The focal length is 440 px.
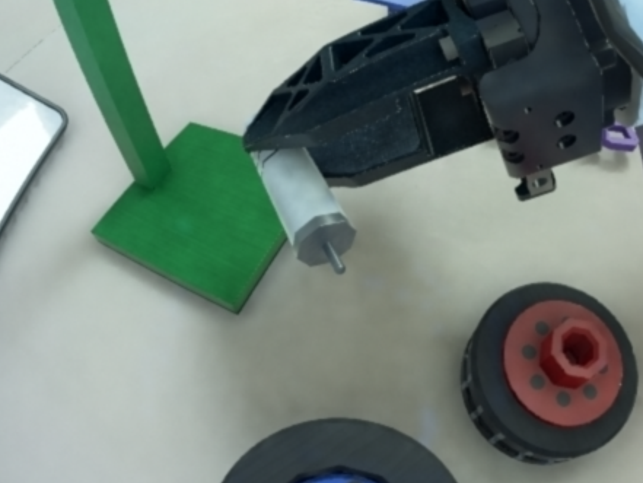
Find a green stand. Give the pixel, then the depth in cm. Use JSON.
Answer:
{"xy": [184, 238], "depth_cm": 20.1}

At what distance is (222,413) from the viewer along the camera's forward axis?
0.163 m

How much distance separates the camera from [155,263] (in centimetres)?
19.4

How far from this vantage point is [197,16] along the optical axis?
36.7cm

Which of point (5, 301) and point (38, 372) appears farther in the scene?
point (5, 301)

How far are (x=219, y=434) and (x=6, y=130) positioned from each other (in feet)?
0.807

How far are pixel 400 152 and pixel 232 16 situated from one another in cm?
30.8

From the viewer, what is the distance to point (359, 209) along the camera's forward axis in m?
0.217

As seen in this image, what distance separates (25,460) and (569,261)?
27.4 cm

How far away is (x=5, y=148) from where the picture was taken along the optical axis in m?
0.237

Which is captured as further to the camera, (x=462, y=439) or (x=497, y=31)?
(x=462, y=439)

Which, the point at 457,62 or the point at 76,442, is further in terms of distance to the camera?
the point at 76,442

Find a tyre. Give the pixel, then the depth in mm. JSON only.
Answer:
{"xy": [505, 422], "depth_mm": 131}

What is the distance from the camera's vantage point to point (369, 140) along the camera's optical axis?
13.8cm

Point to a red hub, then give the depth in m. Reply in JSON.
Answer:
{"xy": [560, 356], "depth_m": 0.127}

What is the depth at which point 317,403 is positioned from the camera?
0.535 feet

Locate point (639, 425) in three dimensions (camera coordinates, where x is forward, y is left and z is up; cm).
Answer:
(14.1, -13.4, -7.9)

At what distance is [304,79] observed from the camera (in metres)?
0.119

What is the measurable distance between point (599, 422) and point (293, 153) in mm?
141

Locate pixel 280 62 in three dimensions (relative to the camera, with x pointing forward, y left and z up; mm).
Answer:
(303, 31, 131)
